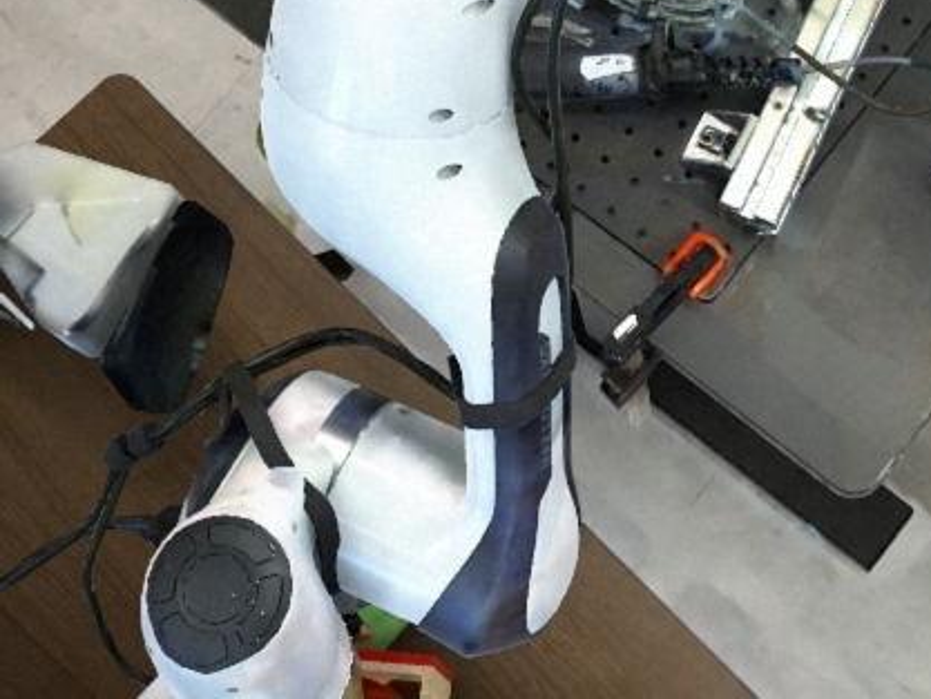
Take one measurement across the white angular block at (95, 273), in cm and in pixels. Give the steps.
Real span ~ 11.3 cm
Edges: (73, 347), (128, 172)
Span in pixels = sqrt((128 - 73)**2 + (347 - 172)**2) = 183 px
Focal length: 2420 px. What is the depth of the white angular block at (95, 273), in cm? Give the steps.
Depth = focal length * real span / span in pixels = 2420 * 11.3 / 183 = 149.4 cm
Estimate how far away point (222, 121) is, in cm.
239.3
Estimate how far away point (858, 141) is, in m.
1.62
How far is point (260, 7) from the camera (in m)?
1.66
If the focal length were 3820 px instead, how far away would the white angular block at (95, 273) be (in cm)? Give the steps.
Depth = focal length * real span / span in pixels = 3820 * 11.3 / 183 = 235.9 cm
